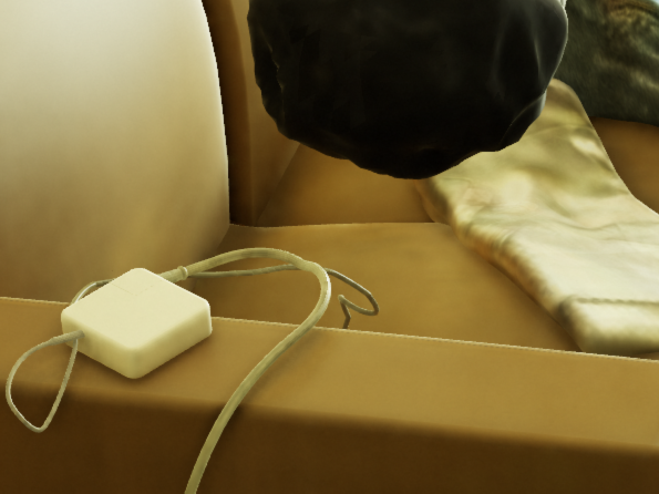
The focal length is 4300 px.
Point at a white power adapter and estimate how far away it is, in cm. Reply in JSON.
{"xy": [138, 306], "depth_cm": 282.5}
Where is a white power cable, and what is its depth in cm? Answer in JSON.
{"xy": [322, 305], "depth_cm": 283.1}
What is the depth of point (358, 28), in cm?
307.0
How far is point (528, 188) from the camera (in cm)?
342.7
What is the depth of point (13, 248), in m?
3.023
